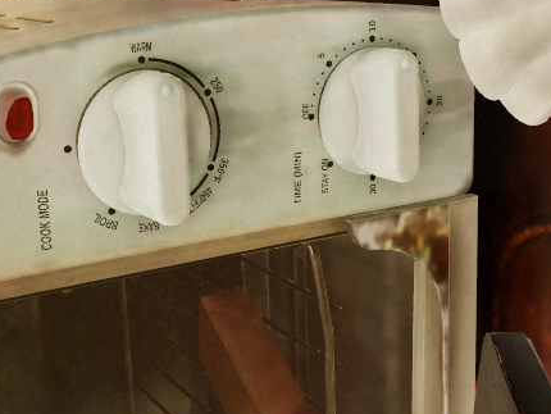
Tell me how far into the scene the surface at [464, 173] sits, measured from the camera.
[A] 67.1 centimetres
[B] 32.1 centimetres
[B]

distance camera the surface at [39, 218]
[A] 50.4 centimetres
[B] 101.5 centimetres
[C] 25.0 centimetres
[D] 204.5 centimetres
[C]

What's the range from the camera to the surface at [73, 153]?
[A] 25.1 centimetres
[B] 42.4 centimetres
[A]

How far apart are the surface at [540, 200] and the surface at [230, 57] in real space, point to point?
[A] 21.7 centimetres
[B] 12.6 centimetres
[B]

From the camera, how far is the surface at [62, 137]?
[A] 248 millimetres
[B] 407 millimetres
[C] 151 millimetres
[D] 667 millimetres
[A]

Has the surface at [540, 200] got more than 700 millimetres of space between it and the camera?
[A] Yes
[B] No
[B]

